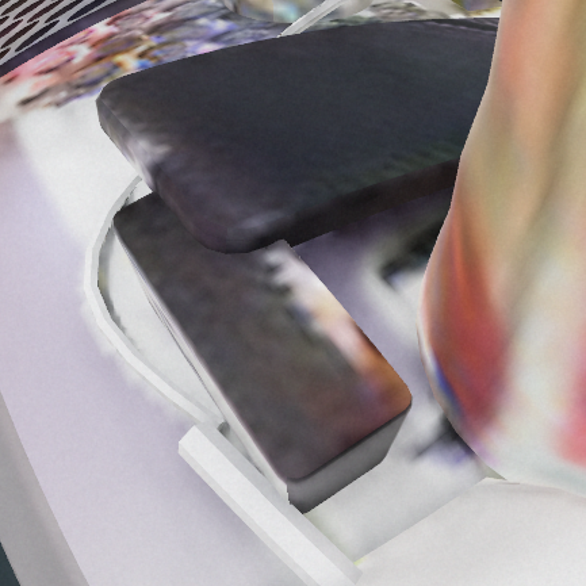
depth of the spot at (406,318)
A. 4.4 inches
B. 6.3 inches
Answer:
A
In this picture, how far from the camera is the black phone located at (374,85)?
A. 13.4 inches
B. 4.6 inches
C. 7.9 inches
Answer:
B
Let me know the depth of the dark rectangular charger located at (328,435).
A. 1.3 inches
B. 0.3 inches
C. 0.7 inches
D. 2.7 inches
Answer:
D
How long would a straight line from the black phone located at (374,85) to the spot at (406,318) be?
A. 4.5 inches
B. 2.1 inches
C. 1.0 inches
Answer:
B
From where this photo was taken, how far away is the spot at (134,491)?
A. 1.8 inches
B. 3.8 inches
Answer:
B
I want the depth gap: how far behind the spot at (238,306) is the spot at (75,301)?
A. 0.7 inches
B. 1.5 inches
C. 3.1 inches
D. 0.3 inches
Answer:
B
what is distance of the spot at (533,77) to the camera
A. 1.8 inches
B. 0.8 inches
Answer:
A
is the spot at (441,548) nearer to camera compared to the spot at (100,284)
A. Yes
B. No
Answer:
A
